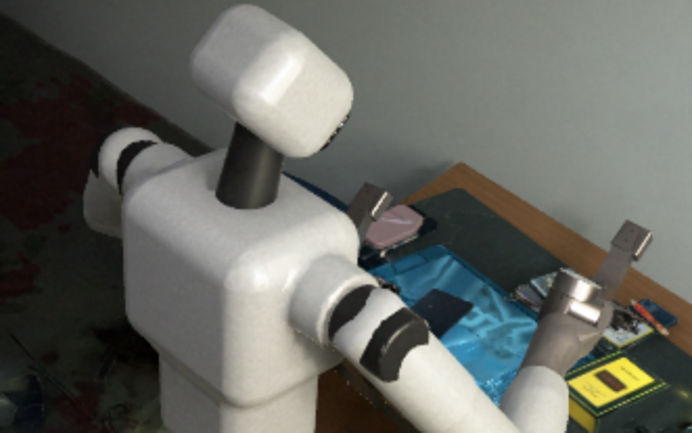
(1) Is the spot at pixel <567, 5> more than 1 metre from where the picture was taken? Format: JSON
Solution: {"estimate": true}
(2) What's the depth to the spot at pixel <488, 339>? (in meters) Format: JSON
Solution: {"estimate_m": 2.21}
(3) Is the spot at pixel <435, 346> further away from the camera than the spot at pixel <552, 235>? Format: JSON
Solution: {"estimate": false}
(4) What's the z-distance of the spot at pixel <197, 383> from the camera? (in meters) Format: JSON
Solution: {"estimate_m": 1.76}
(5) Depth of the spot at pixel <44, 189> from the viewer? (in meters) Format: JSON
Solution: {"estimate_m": 3.17}
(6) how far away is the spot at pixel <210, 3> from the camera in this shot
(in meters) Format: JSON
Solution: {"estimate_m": 3.24}
